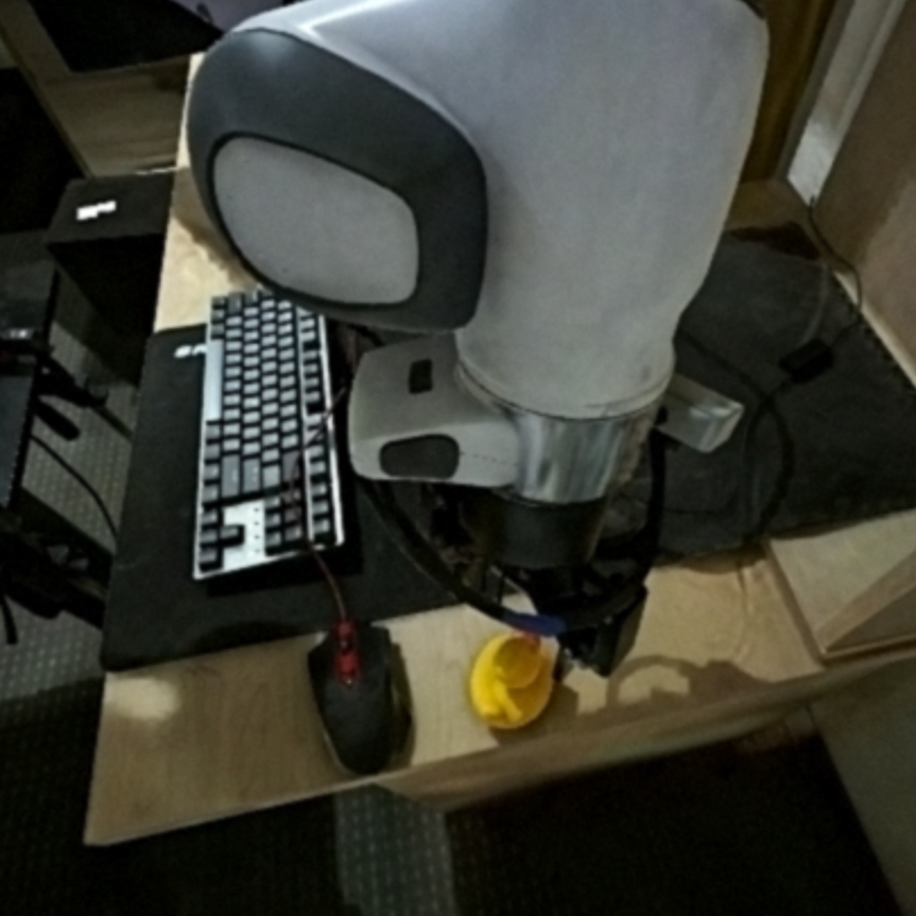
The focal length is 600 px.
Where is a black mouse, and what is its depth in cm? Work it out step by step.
Pixel: (349, 718)
Endpoints: (341, 623), (377, 775)
Span in the image = sqrt((377 - 341)^2 + (775 - 623)^2) = 156 px
Actual span ≈ 12.1 cm
Depth = focal length * actual span / span in the image = 600 * 12.1 / 156 = 46.5 cm
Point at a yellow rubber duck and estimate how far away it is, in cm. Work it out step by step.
Pixel: (507, 661)
Endpoints: (475, 669), (551, 691)
Span in the image = sqrt((551 - 475)^2 + (691 - 669)^2) = 79 px
Actual span ≈ 6.1 cm
Depth = focal length * actual span / span in the image = 600 * 6.1 / 79 = 46.3 cm
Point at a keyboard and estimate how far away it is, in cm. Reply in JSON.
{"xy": [292, 385], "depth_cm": 60.4}
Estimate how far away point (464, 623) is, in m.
0.513
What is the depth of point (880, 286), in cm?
66.0
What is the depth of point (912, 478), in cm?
55.4
